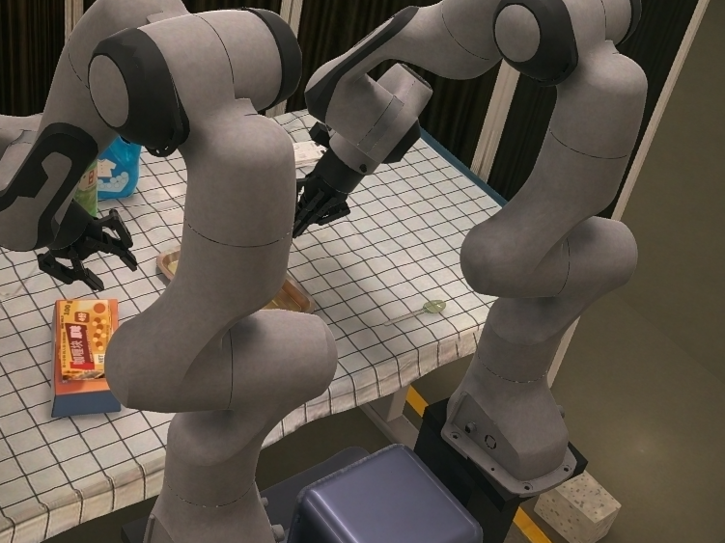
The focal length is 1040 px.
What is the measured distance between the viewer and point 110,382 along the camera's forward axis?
1.119 metres

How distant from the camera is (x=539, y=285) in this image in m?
1.381

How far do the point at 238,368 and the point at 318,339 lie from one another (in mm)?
95

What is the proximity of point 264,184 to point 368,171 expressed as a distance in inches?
27.90

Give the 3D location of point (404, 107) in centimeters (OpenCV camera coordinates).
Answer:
(6.4, -24.7, 156.7)

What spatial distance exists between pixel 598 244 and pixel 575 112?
0.217 meters

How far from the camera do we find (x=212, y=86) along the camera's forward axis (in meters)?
0.982

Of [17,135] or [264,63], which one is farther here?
[17,135]

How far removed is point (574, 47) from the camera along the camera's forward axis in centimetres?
121.3

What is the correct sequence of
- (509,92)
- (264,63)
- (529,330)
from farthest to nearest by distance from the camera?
(509,92) > (529,330) > (264,63)

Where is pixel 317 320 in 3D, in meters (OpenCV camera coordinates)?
(-0.051, 0.055, 1.179)

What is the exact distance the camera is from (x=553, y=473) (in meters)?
1.561

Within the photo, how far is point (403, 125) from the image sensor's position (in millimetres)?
1550

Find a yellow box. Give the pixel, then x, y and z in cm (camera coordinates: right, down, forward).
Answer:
[83, 345], at (-40.8, 10.9, 154.2)

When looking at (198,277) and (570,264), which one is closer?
(198,277)

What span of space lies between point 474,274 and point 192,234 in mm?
467

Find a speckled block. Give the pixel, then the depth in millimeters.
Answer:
(580, 499), 2372 millimeters

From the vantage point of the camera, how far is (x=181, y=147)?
1.004 metres

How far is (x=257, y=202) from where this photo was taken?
993mm
